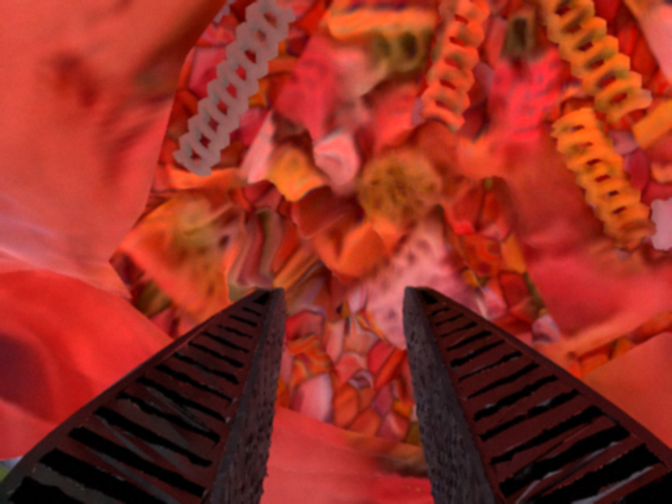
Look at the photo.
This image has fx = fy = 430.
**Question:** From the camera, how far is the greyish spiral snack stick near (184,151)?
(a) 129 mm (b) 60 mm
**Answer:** a

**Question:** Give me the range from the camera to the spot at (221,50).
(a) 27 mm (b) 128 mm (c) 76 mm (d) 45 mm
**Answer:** b

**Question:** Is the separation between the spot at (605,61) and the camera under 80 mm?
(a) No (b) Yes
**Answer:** a

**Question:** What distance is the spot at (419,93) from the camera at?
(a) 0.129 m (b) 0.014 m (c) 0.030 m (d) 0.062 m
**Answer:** a

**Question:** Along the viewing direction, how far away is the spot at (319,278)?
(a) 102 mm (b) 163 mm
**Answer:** b

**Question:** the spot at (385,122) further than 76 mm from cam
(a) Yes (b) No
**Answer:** a

